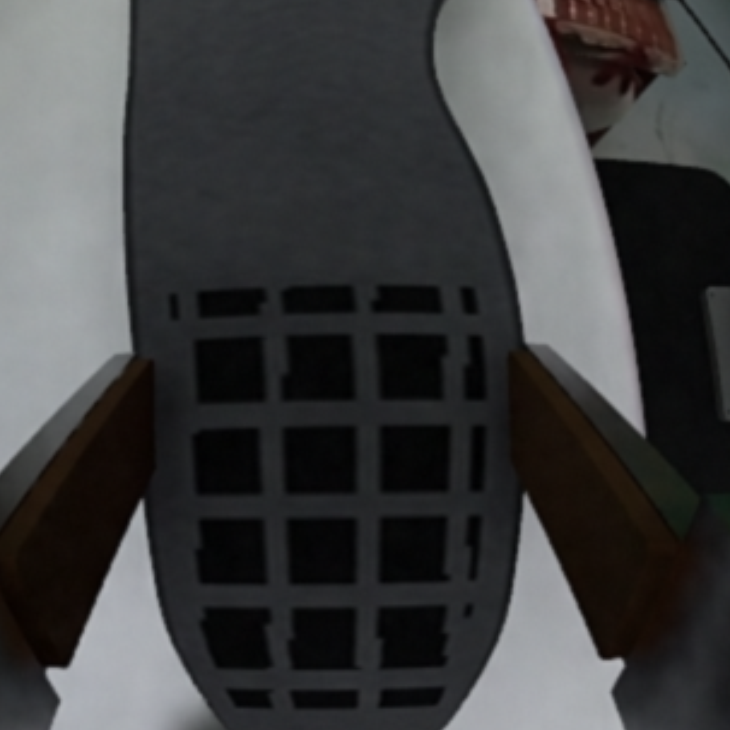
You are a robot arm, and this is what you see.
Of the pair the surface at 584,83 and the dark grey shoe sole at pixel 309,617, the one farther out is the surface at 584,83.
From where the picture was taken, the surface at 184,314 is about 0.082 m away.
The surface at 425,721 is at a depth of 0.073 m.
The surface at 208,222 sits 0.086 m from the camera.
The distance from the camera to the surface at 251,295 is 0.083 m.
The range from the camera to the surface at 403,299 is 0.084 m.
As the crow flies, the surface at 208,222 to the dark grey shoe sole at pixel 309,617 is 0.064 m.
